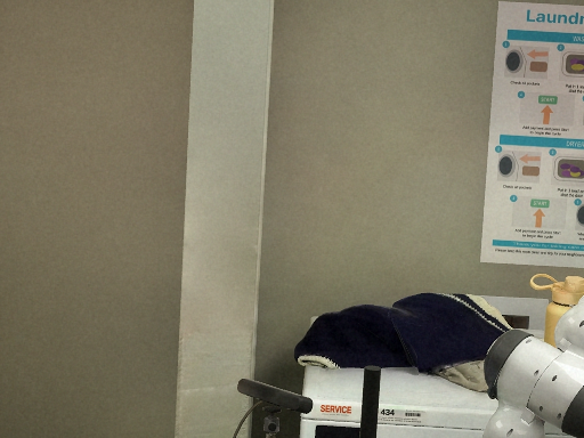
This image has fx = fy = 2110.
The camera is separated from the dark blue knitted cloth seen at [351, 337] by 4.44m.
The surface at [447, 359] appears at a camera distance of 4.39m.
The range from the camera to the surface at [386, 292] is 4.93m.
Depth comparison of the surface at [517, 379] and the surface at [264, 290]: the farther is the surface at [264, 290].
